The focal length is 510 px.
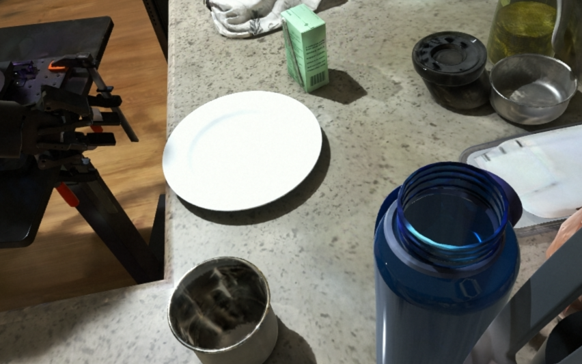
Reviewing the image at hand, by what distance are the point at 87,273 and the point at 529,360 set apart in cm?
150.0

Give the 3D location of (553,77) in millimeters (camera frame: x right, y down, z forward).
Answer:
(371, -147, 707)

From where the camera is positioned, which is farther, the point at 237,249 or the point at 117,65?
the point at 117,65

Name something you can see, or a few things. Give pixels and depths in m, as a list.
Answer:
- black cylinder [460,85]: 0.689 m
- green carton [302,63]: 0.743 m
- blue water bottle [431,311]: 0.293 m
- metal bowl [542,89]: 0.716 m
- white plate [208,168]: 0.702 m
- metal cup [241,322]: 0.555 m

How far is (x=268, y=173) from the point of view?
2.236ft

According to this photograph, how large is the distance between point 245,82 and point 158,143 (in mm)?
1291

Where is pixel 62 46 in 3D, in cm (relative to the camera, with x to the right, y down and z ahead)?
(-49.2, -29.1, 110.8)

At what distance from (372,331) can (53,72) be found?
0.84 metres

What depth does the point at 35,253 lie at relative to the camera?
1764mm

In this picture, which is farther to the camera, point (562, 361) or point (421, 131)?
point (421, 131)

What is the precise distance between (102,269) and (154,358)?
123.6cm

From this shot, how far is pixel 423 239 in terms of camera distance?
0.27 m

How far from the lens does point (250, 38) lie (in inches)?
35.10

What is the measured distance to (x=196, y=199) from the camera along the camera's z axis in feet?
2.13

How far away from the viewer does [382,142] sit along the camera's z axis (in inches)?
27.39

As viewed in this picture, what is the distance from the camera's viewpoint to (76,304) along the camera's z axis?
1.970 ft

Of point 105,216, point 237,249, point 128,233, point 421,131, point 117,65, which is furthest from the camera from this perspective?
point 117,65

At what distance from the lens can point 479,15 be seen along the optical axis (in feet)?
2.78
